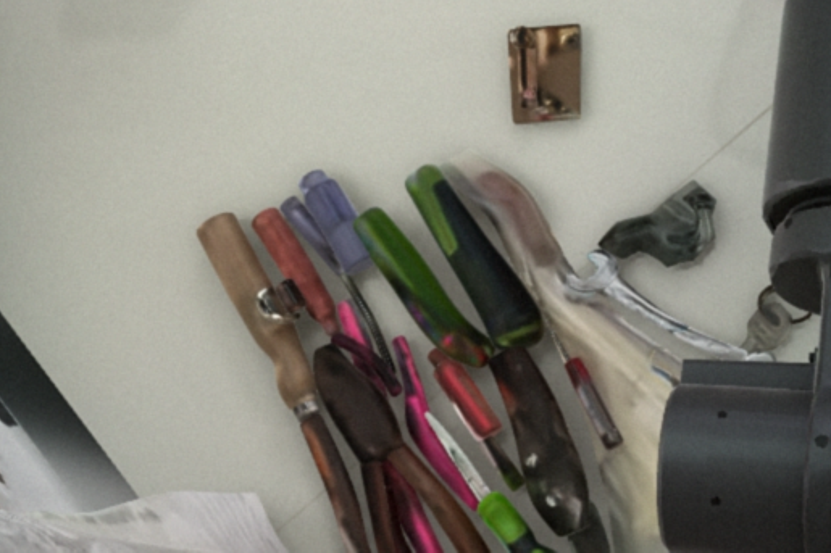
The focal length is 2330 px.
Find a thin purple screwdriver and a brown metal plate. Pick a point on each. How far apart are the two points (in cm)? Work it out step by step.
Thin purple screwdriver: at (317, 242), depth: about 128.1 cm
Brown metal plate: at (546, 89), depth: about 126.6 cm
Gap across the image: about 15.0 cm
Depth gap = 128.1 - 126.6 = 1.5 cm
Straight-line distance = sqrt(gap across the image^2 + depth gap^2) = sqrt(15.0^2 + 1.5^2) = 15.1 cm
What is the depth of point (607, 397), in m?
1.213
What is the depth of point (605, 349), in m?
1.218
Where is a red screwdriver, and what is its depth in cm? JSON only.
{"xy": [307, 281], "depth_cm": 126.7}
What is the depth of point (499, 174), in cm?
125.6
